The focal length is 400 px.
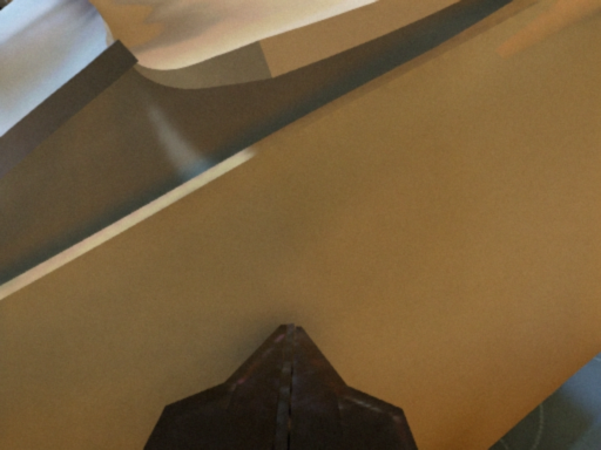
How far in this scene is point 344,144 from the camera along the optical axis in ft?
0.211

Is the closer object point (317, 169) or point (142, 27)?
point (317, 169)

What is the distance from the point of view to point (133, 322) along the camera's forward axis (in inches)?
2.43

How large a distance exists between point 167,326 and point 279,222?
25mm

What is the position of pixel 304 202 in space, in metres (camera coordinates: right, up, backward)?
(0.001, 0.004, -0.066)

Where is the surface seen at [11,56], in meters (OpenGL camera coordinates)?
(-0.125, 0.073, -0.173)

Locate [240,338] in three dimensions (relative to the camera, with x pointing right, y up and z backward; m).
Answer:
(-0.011, -0.020, -0.072)

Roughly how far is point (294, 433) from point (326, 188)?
0.039 m

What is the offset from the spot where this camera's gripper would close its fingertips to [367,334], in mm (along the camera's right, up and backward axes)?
(16, -3, -8)

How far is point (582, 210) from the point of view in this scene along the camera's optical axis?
0.334 ft

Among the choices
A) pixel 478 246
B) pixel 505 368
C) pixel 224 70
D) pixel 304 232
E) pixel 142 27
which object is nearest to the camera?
pixel 224 70

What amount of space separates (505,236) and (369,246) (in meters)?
0.037

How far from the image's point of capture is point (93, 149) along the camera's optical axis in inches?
5.17

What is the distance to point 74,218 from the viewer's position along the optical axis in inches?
4.00

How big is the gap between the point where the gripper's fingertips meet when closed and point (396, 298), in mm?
23

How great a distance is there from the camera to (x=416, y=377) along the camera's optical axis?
10.2 centimetres

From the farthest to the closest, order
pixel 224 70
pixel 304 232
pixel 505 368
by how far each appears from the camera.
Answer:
pixel 505 368 → pixel 304 232 → pixel 224 70

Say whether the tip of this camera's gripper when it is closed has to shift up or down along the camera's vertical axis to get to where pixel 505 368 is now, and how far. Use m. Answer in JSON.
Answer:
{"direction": "down", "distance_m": 0.022}

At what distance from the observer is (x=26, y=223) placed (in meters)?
0.111

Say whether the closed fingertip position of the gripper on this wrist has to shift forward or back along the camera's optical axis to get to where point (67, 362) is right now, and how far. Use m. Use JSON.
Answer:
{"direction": "back", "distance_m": 0.018}

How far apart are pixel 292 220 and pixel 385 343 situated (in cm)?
4.1

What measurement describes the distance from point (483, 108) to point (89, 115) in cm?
13.2

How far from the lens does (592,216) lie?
0.105 m

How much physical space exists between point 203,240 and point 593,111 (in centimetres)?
8.8

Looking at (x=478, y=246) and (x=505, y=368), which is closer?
(x=478, y=246)

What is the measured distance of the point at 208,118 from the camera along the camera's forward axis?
0.121 meters

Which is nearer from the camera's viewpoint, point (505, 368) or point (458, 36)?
point (458, 36)
